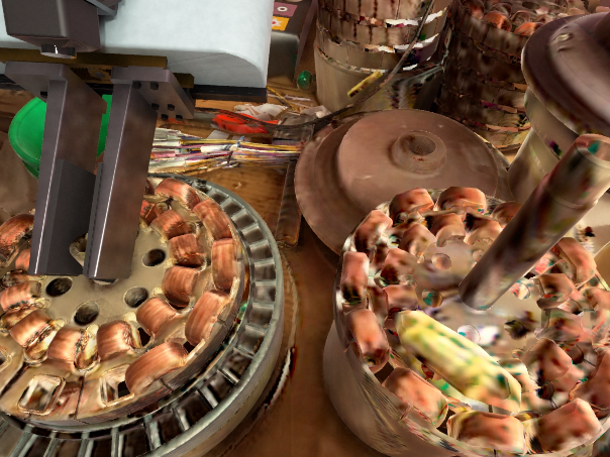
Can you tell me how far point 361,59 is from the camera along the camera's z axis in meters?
0.32

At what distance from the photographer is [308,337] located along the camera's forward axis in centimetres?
23.9

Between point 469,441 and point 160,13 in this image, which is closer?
point 469,441

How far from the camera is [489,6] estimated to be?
296mm

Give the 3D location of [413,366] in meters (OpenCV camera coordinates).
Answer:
(0.041, 0.052, 0.133)

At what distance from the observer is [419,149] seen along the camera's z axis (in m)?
0.27

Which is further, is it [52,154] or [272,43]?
[272,43]

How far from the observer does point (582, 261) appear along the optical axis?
0.509 feet

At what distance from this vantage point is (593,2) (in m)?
0.30

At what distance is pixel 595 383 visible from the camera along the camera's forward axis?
0.421 ft

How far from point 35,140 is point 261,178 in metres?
0.53

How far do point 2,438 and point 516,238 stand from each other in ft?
0.76

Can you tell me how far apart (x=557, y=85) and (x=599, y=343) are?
128 millimetres

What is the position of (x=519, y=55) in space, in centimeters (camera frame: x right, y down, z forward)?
(16.8, -13.5, 27.8)

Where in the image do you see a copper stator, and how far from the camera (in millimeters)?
(521, 367), 128 millimeters

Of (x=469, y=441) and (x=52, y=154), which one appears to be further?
(x=52, y=154)

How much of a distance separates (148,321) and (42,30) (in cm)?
12.4

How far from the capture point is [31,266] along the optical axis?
15.5 cm
